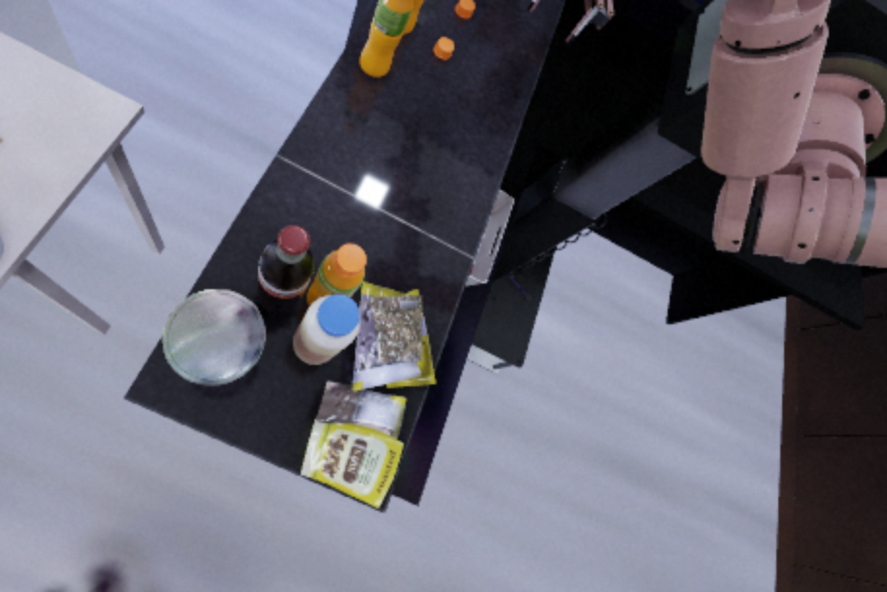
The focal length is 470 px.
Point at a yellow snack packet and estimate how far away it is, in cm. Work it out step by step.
Location: (371, 457)
Endpoints: (308, 439), (393, 476)
Apparent size = √((393 - 308)² + (476 - 439)²) = 93 px
True size ≈ 11.0 cm
Depth = focal length × true size / apparent size = 470 × 11.0 / 93 = 55.6 cm
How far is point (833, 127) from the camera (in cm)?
50.6
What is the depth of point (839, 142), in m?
0.487
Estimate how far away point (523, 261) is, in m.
1.426
